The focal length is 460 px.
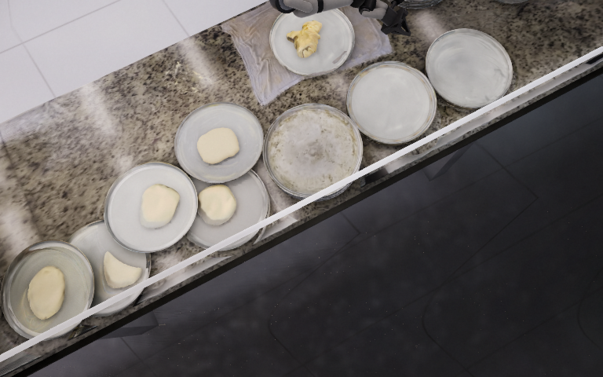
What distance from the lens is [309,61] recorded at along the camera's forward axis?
1881mm

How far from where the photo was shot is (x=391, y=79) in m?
1.82

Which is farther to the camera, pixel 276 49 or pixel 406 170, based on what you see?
pixel 276 49

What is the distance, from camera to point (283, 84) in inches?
73.04

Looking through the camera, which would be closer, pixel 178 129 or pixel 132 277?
pixel 132 277

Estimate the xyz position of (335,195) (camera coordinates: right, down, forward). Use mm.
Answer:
(127, 28, 1708)

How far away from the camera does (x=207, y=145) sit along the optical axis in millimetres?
1754

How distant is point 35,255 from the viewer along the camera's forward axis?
5.480 ft

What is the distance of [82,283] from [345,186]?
1006 mm

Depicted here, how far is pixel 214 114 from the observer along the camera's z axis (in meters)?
1.82

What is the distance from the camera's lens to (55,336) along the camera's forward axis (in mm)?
1600

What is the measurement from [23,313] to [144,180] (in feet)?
2.06

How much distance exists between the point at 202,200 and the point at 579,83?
156.4cm

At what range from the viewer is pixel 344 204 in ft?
5.67

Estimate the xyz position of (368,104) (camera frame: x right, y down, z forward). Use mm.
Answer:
(263, -330, 1795)

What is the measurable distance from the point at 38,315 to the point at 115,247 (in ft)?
1.11
